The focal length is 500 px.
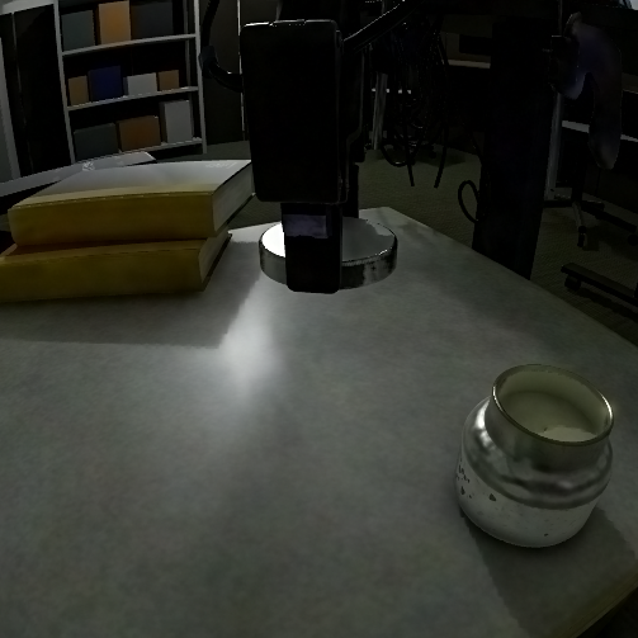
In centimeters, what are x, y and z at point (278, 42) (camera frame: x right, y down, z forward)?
(-1.1, -7.8, 12.7)

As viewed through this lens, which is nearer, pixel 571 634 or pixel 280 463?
pixel 571 634

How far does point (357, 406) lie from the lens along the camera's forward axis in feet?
1.011

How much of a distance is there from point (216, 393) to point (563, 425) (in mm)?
212

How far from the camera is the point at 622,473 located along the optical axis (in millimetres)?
248

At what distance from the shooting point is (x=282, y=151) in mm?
148

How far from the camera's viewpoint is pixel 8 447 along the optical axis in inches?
10.68

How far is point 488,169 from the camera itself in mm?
640

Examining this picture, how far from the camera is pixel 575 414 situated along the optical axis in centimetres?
22.8

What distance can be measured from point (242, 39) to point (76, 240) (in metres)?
0.418

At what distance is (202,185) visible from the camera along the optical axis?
46.5cm

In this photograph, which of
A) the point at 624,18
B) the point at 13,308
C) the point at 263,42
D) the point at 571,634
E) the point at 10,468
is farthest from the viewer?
the point at 13,308

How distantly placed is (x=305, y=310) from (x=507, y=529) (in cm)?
25.8

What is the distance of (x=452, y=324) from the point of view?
0.400m

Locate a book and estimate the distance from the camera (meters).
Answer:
(183,204), 0.445 meters

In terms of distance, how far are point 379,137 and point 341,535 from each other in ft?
1.860

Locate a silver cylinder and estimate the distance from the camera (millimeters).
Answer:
(372,249), 214 millimeters

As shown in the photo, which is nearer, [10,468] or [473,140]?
[10,468]

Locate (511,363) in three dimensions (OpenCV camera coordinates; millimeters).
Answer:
(142, 30, 350)
